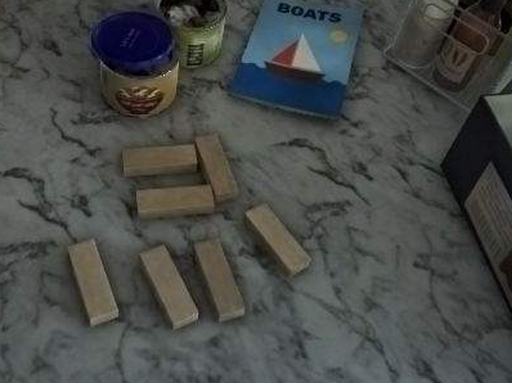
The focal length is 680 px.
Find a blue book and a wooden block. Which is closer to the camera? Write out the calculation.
Blue book: pixel (318, 59), depth ≈ 82.7 cm
Wooden block: pixel (281, 253), depth ≈ 64.8 cm
Depths: 64.8 < 82.7
Closer: wooden block
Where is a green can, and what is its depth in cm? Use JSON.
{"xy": [201, 45], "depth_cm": 77.9}
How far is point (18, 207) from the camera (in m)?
0.656
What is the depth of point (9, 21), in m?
0.812
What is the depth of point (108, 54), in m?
0.709
